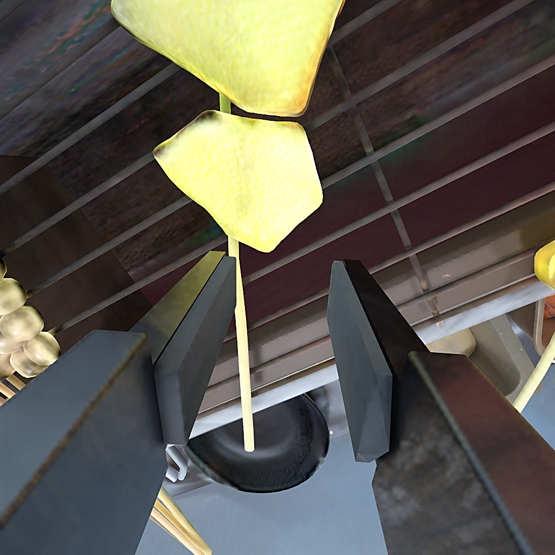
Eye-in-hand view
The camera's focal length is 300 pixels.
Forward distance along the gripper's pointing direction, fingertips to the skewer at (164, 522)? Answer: 0.031 m
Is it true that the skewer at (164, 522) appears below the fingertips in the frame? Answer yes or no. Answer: yes
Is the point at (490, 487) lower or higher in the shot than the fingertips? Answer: lower
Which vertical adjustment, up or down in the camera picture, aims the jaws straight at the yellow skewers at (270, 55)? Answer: up
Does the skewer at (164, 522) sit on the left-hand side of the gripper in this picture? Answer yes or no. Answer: yes
